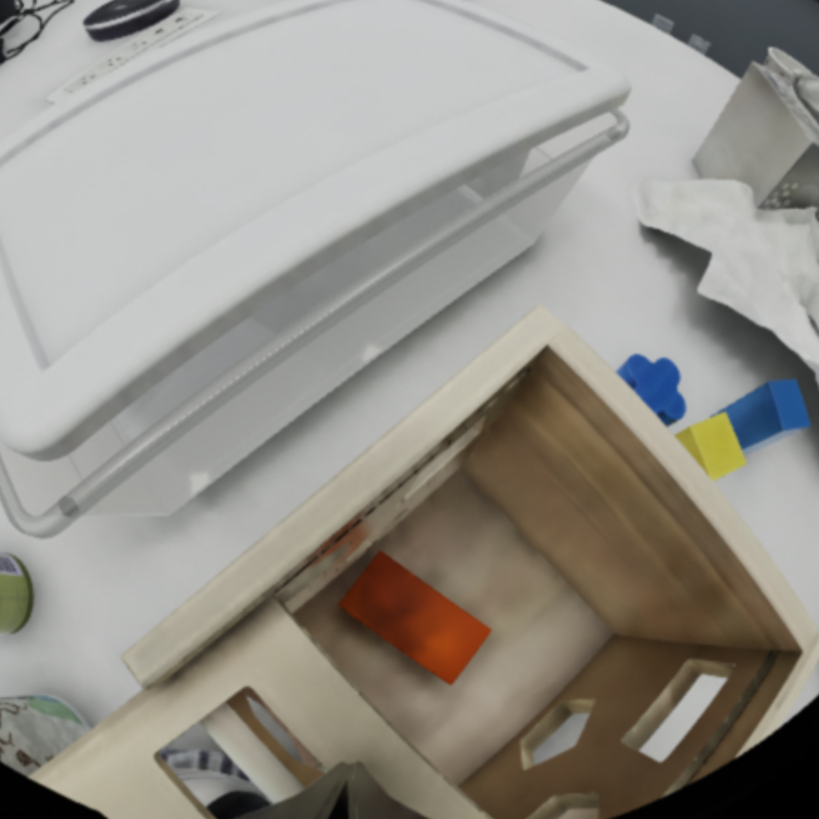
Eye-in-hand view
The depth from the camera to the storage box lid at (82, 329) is 5in.
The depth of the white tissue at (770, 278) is 10in.
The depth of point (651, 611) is 6in.
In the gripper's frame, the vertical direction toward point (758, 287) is up.
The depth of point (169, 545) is 9in.
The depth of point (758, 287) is 10in.
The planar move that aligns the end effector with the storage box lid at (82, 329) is 3in to the left and 4in up.
